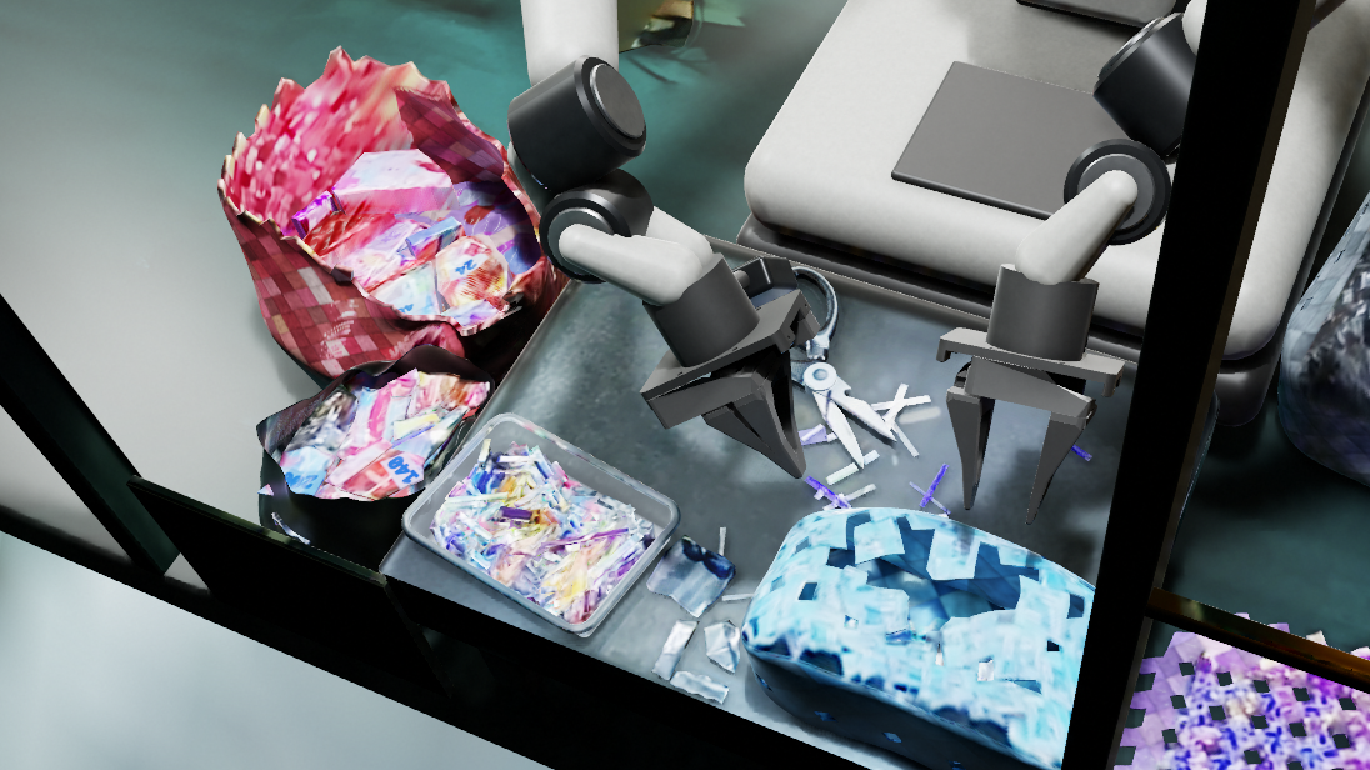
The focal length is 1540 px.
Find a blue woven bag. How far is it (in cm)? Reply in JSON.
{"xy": [945, 589], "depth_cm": 108.2}
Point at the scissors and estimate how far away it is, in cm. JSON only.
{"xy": [831, 389], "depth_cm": 117.4}
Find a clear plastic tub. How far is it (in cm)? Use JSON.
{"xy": [596, 470], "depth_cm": 113.2}
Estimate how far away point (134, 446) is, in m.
1.49
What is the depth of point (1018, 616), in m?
0.95
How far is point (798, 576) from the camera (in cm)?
98.0
